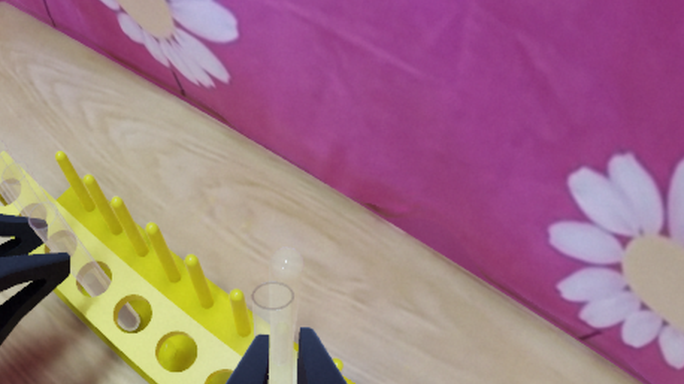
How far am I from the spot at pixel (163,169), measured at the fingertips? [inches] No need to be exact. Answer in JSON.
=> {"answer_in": 12}
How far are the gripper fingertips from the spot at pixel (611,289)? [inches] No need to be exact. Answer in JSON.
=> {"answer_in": 10}
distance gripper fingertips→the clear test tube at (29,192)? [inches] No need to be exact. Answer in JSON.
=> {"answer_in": 6}
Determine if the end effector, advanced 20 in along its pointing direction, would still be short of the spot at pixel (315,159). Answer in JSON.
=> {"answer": false}
